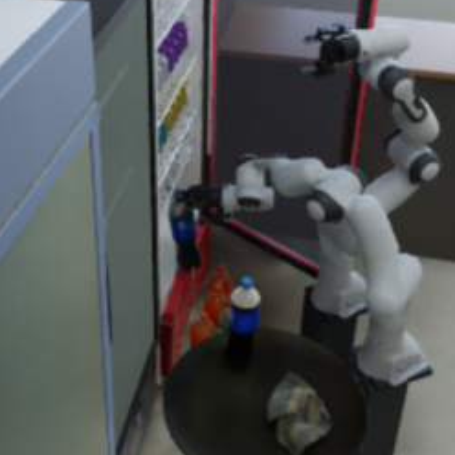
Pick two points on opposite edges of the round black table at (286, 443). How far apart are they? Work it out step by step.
Actual size ≈ 48.9 cm
Edge pixels: (174, 443), (362, 443)
Size in the image = 362 - 174 = 188 px
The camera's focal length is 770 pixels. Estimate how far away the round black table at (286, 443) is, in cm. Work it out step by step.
Distance from the camera = focal length × actual size / size in the image = 770 × 48.9 / 188 = 200.3 cm
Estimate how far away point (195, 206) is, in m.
2.714
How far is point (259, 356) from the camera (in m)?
2.290
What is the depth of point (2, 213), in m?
1.112
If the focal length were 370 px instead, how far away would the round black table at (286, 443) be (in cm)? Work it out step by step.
Distance from the camera = focal length × actual size / size in the image = 370 × 48.9 / 188 = 96.2 cm
